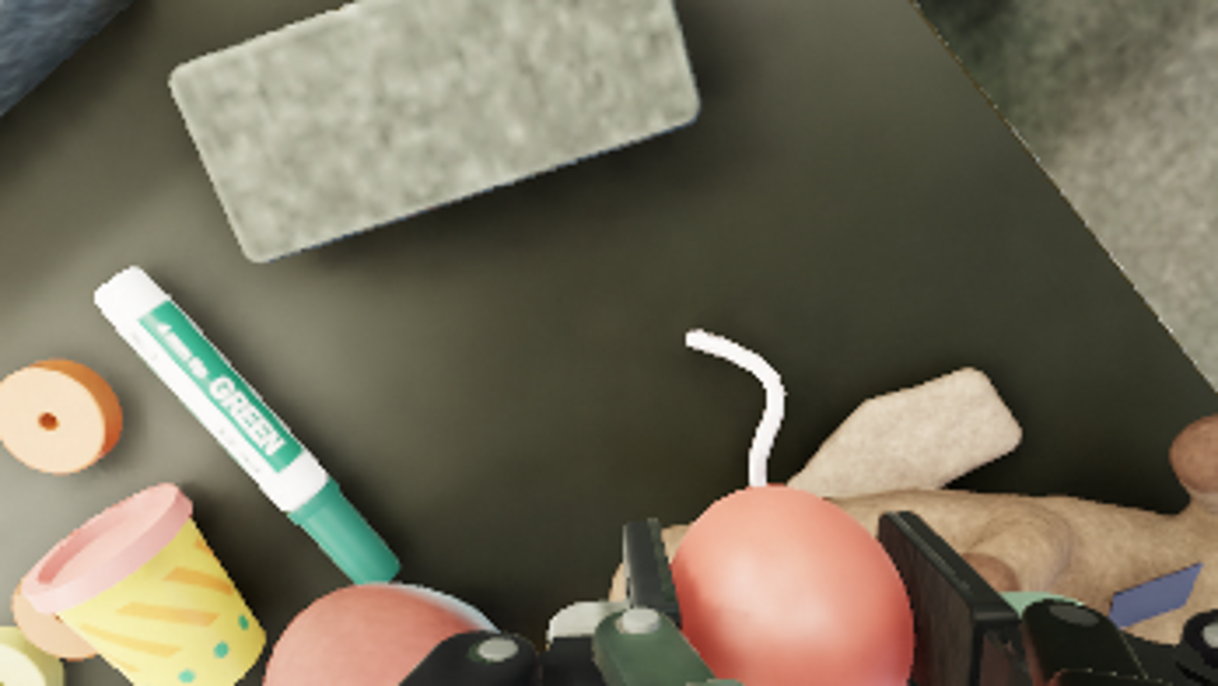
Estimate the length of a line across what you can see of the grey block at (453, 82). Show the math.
Physical size: about 12.6 cm
Opposite edges: (206, 165), (674, 9)
Apparent size = sqrt((674 - 206)^2 + (165 - 9)^2) = 493 px
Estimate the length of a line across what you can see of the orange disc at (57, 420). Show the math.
Physical size: about 3.6 cm
Opposite edges: (57, 360), (57, 471)
Apparent size = 471 - 360 = 111 px
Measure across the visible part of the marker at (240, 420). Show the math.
Physical size: about 8.4 cm
Opposite edges: (112, 280), (310, 496)
Apparent size = sqrt((310 - 112)^2 + (496 - 280)^2) = 293 px
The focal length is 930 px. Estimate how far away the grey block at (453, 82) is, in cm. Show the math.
Depth = focal length * physical size / apparent size = 930 * 12.6 / 493 = 23.8 cm
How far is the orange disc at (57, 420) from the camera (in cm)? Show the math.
Depth = focal length * physical size / apparent size = 930 * 3.6 / 111 = 30.2 cm
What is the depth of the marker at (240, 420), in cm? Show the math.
Depth = focal length * physical size / apparent size = 930 * 8.4 / 293 = 26.7 cm
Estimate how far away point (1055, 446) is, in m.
0.297
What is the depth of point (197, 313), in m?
0.288
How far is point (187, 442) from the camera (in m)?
0.302
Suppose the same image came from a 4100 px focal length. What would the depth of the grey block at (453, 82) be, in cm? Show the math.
Depth = focal length * physical size / apparent size = 4100 * 12.6 / 493 = 104.8 cm
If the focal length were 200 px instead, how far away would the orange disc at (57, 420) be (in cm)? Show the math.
Depth = focal length * physical size / apparent size = 200 * 3.6 / 111 = 6.5 cm
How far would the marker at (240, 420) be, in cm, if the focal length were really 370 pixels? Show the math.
Depth = focal length * physical size / apparent size = 370 * 8.4 / 293 = 10.6 cm
